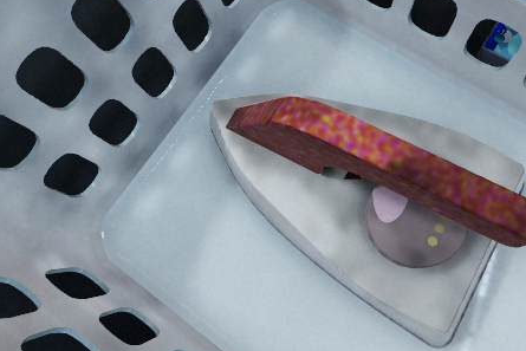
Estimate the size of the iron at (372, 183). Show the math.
Physical size: about 10.7 cm
Edges: (250, 95), (486, 264)
Apparent size = sqrt((486 - 250)^2 + (264 - 95)^2) = 290 px
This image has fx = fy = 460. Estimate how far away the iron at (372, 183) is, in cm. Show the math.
Distance = focal length * physical size / apparent size = 460 * 10.7 / 290 = 17.0 cm
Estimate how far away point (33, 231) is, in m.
0.16
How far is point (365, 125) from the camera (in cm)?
12.4
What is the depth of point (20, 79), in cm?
23.3
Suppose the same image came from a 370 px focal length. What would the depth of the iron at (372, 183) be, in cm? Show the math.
Distance = focal length * physical size / apparent size = 370 * 10.7 / 290 = 13.7 cm
